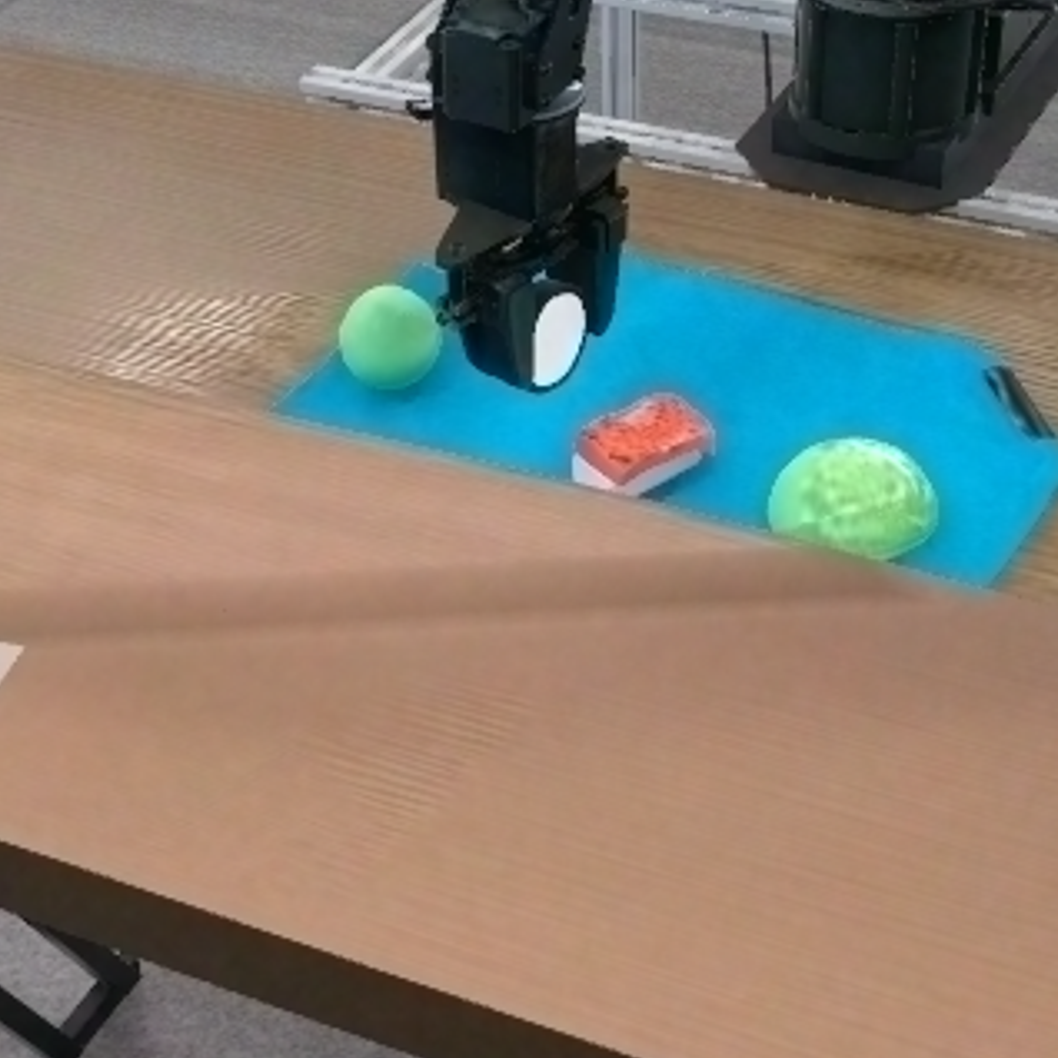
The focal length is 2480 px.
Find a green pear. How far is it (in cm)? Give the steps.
Location: (394, 327)
Edges: (390, 286), (390, 389)
Apparent size = 389 - 286 = 103 px
Physical size ~ 4.2 cm
Distance = focal length * physical size / apparent size = 2480 * 4.2 / 103 = 101.1 cm
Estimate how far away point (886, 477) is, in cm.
92.5
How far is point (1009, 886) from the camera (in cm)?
61.1
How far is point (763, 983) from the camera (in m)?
0.59
